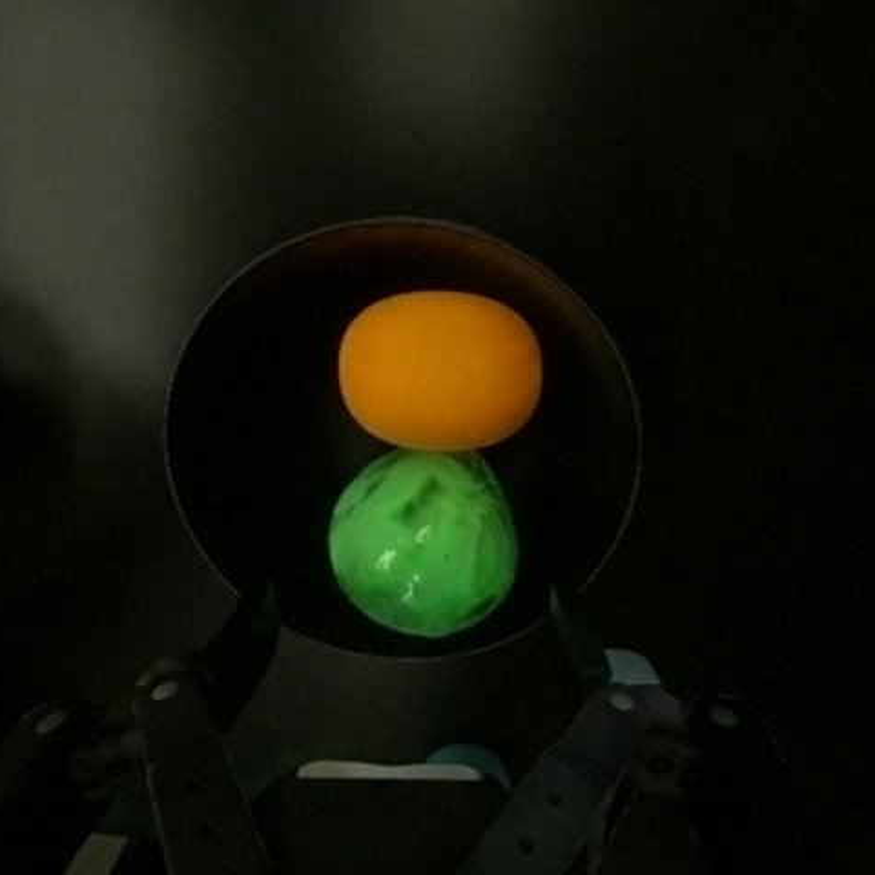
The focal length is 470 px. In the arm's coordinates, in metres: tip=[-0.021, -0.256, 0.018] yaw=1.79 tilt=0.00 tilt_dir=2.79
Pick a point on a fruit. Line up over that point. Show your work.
Fruit: at (454, 341)
Going straight down, the gripper lands at: (429, 482)
Error right in the image ≈ 0.013 m
Error up in the image ≈ 0.080 m
Image right, in the arm's axes = (cos(yaw), sin(yaw)) = (cos(1.79), sin(1.79)) = (-0.217, 0.976)
Image up, in the arm's axes = (-sin(yaw), cos(yaw)) = (-0.976, -0.217)
Move = error right × image right + error up × image up = 0.013 × (-0.217, 0.976) + 0.080 × (-0.976, -0.217) = (-0.081, -0.005) m
Target = tip + move = (-0.021, -0.256) + (-0.081, -0.005) = (-0.102, -0.261) m
Distance to move = √((-0.081)² + (-0.005)²) = 0.081 m
Lined up already (within 0.02 m)? 0.081 ≥ 0.02, so no
